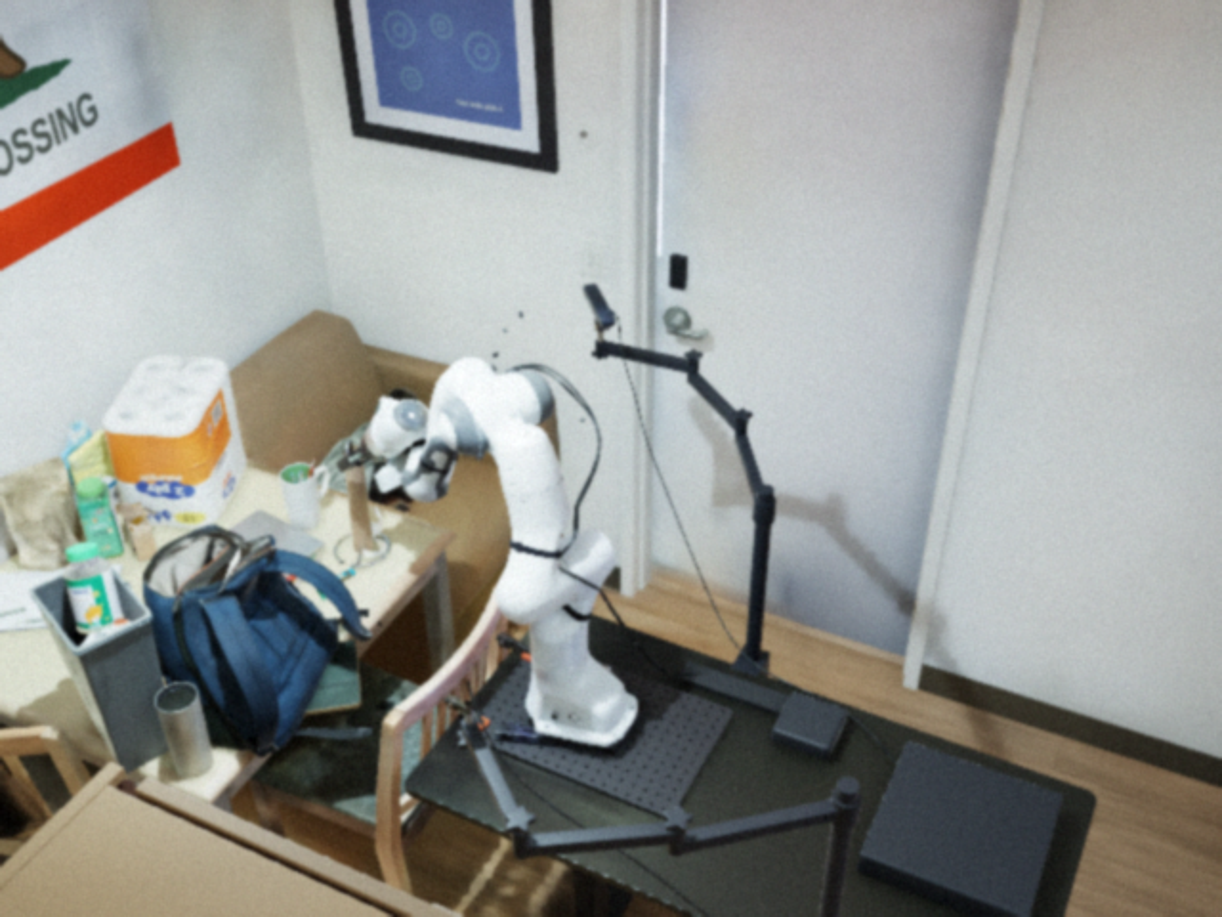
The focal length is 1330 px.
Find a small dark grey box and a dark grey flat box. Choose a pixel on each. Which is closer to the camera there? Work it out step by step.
Small dark grey box: pixel (820, 726), depth ≈ 262.9 cm
Dark grey flat box: pixel (995, 870), depth ≈ 233.6 cm
Comparison: 233.6 < 262.9
Answer: dark grey flat box
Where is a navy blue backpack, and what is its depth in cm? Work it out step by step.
Pixel: (201, 623)
Edges: (244, 539), (283, 746)
Span in pixels = √((283 - 244)² + (746 - 539)²) = 211 px
Real span ≈ 43.0 cm
Depth = focal length × real span / span in pixels = 1330 × 43.0 / 211 = 271.0 cm
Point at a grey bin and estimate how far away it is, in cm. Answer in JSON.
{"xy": [113, 665], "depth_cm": 245.5}
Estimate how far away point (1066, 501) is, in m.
3.285
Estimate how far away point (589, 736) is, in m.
2.583
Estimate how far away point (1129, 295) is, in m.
2.932
